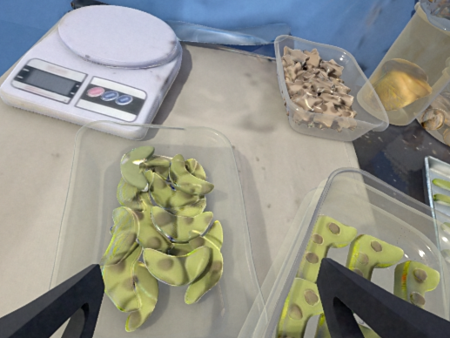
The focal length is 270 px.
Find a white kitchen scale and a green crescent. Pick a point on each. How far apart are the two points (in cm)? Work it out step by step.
White kitchen scale: at (88, 80), depth ≈ 29.9 cm
Green crescent: at (165, 226), depth ≈ 21.1 cm
Difference across the image ≈ 18.0 cm
Depth difference = 29.9 − 21.1 = 8.8 cm
Distance = √(difference across the image² + depth difference²) = √(18.0² + 8.8²) = 20.0 cm
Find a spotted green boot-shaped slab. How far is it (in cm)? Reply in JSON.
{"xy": [366, 261], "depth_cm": 20.4}
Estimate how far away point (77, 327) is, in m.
0.10
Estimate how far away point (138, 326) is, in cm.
18.0
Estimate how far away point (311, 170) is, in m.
0.32
